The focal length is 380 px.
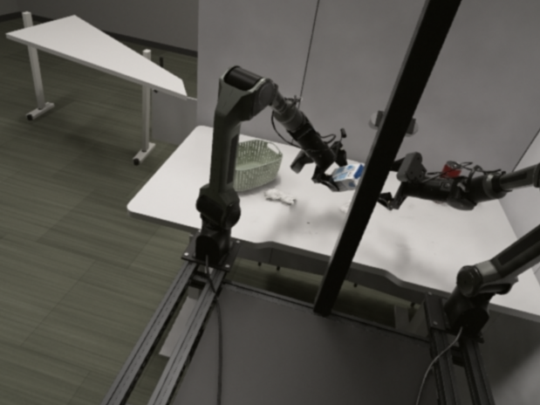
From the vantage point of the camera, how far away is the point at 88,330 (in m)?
1.57

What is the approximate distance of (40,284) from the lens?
1712 mm

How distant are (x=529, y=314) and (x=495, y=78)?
726mm

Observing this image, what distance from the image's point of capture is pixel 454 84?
1.25 m

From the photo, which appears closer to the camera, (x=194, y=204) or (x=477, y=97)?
(x=194, y=204)

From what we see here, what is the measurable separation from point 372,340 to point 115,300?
1.26 m

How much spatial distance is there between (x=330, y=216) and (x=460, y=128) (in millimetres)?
582

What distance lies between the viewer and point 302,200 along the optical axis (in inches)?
48.58

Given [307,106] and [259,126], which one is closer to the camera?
[307,106]

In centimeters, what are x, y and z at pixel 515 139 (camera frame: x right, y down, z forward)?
(85.1, -22.0, 131.9)

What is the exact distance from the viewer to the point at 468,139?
1.35 metres

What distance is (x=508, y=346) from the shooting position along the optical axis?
1.17 metres

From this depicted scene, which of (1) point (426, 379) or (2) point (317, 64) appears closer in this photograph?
(1) point (426, 379)

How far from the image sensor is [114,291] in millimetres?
1739

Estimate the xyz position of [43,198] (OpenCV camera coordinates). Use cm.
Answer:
(-130.2, -2.3, 216.9)

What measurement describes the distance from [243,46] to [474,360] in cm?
116.3

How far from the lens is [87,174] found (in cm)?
241.1

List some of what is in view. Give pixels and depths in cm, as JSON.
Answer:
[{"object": "light green basket", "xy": [254, 175], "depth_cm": 119.1}, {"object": "crumpled white paper", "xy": [289, 202], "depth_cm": 119.1}]
